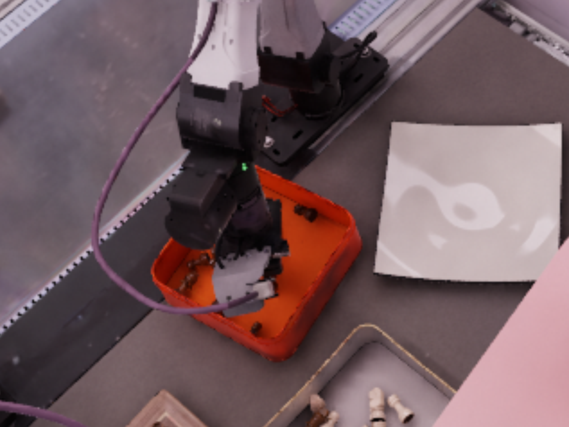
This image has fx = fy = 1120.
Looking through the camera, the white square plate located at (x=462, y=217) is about 1.32 m away.
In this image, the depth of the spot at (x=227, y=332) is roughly 1.31 m.
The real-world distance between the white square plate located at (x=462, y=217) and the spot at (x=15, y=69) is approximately 0.67 m.
